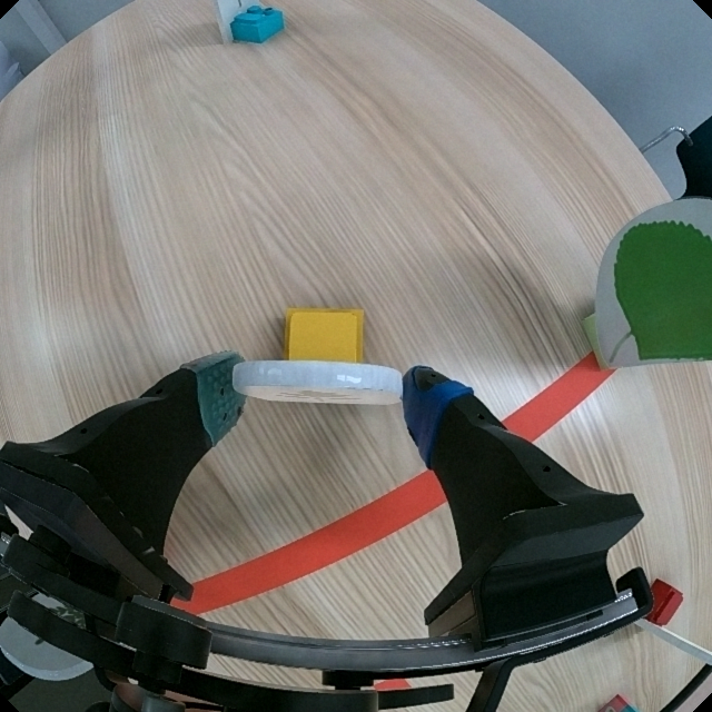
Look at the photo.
**Question:** Give me the range from the camera to the toy @ x=312, y=332. Measure in m. Number only.
**Answer:** 0.131

**Question:** Need depth of the narrow brown leaf white card @ x=247, y=29 from the camera. Measure in m. Number only.
**Answer:** 0.168

**Question:** what is distance between the spot at x=230, y=353 and the toy @ x=312, y=332
Measure in m. Number only.
**Answer:** 0.036

**Question:** Give the depth of the spot at x=532, y=264 relative to the camera. Measure in m. Number only.
**Answer:** 0.166

**Question:** Who's closer to the camera, the spot at x=230, y=353 or the spot at x=375, y=73?
**Answer:** spot at x=230, y=353

**Question:** Which would the camera see as farther away: the spot at x=249, y=76 or the spot at x=555, y=468?
**Answer:** spot at x=249, y=76

**Question:** Depth estimate for the spot at x=169, y=121, please. Measure in m. Number only.
**Answer:** 0.172

